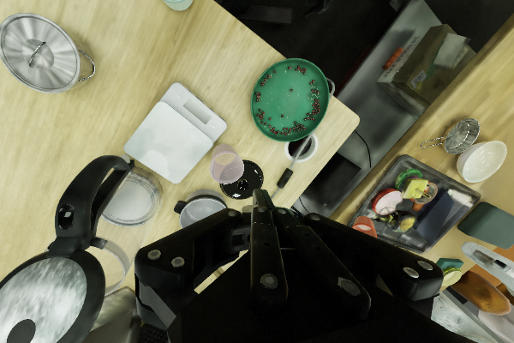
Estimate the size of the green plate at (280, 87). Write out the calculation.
Actual size ≈ 18.7 cm
Edges: (262, 72), (316, 127)
Size in pixels = √((316 - 262)² + (127 - 72)²) = 77 px
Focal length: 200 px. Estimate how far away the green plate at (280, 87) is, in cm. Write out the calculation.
Depth = focal length · actual size / size in pixels = 200 · 18.7 / 77 = 48.6 cm
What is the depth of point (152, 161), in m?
0.457
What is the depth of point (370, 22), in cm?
117.3
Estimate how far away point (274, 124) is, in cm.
48.8
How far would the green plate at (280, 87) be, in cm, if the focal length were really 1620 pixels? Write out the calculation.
Depth = focal length · actual size / size in pixels = 1620 · 18.7 / 77 = 393.4 cm
